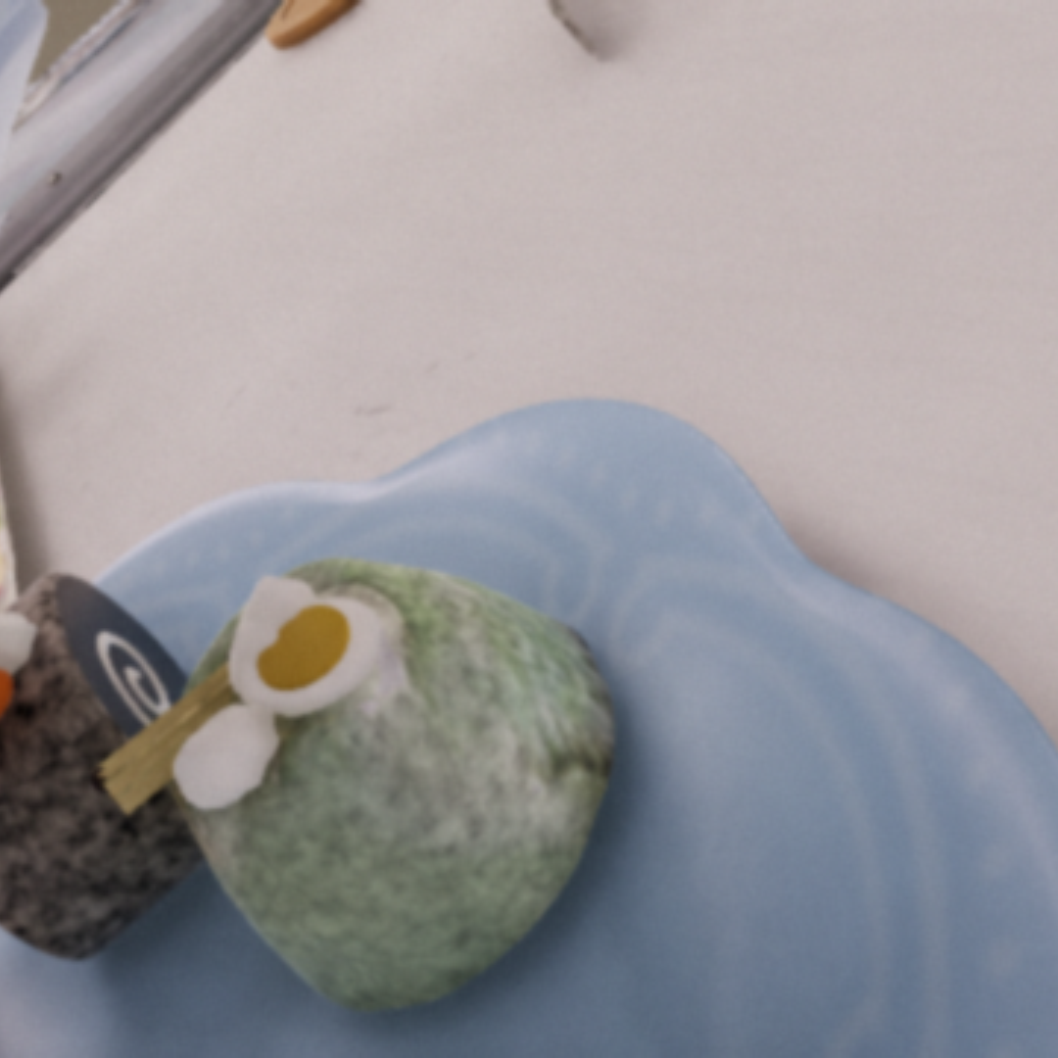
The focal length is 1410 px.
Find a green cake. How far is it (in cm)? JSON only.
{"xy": [480, 750], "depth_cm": 15.6}
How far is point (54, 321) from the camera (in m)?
0.554
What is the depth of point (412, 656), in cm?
15.8
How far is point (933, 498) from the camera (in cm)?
17.6
